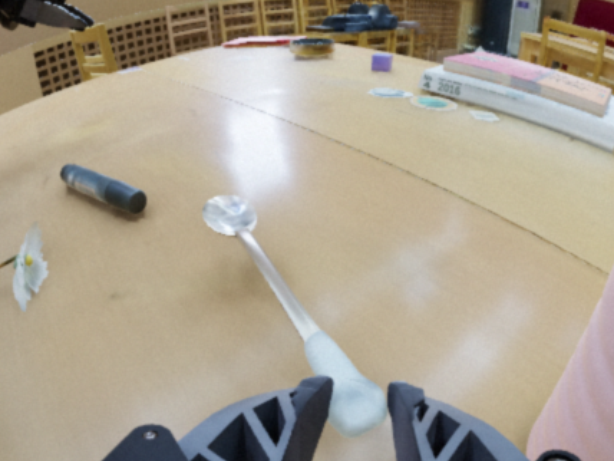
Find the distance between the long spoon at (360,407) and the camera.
106 mm.

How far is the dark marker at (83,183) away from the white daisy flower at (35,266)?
95 mm.

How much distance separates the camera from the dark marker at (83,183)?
291 mm.

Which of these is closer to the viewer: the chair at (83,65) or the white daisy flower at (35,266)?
The white daisy flower.

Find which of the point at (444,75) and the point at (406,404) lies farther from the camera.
The point at (444,75).

